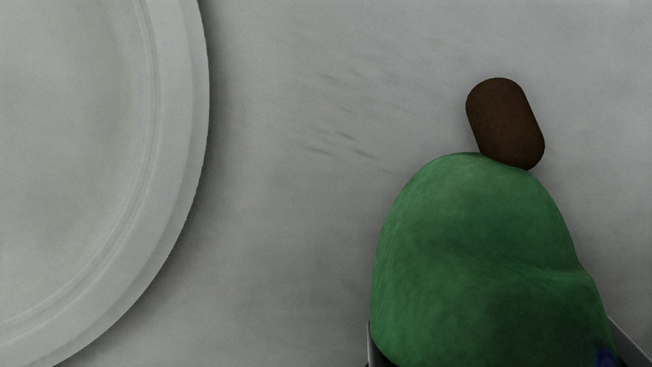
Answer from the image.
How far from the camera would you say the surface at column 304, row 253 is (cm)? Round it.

20 cm.

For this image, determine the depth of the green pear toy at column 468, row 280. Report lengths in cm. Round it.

14 cm.

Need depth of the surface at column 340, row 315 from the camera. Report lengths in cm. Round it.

20 cm.

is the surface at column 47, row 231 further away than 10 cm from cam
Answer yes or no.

Yes.

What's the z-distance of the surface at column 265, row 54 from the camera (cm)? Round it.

19 cm.

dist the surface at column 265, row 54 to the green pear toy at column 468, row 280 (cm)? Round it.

9 cm.

